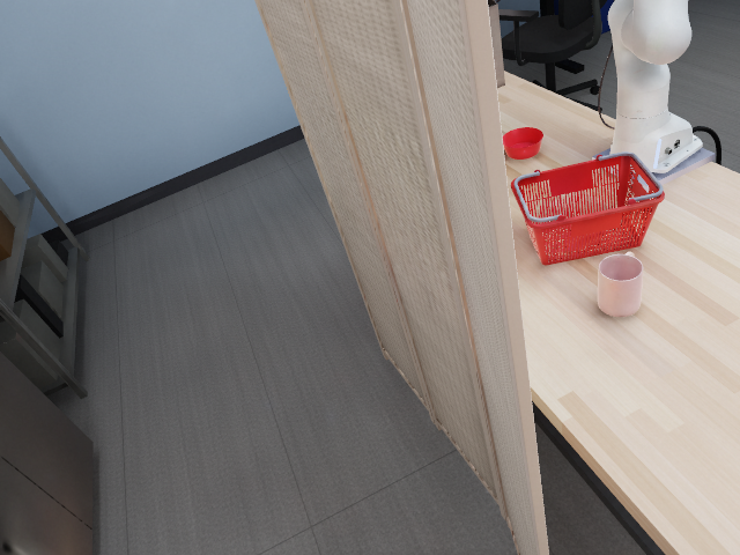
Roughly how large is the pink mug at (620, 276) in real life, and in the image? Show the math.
True size ≈ 12.2 cm
Edge pixels: (620, 254), (620, 316)
Size in pixels = 316 − 254 = 62 px
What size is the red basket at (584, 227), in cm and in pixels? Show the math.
True size ≈ 27.7 cm
Edge pixels: (526, 223), (663, 190)
Size in pixels = √((663 − 526)² + (223 − 190)²) = 141 px
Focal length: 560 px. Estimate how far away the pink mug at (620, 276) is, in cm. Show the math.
Depth = focal length × true size / size in pixels = 560 × 12.2 / 62 = 110.2 cm
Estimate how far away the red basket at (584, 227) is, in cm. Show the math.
Depth = focal length × true size / size in pixels = 560 × 27.7 / 141 = 110.0 cm
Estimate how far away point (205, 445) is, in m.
2.13
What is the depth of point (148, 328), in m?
2.76
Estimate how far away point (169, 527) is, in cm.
190.6
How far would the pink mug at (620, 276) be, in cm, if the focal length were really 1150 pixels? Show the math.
Depth = focal length × true size / size in pixels = 1150 × 12.2 / 62 = 226.3 cm
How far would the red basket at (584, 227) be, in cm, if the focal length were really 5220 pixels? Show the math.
Depth = focal length × true size / size in pixels = 5220 × 27.7 / 141 = 1025.5 cm
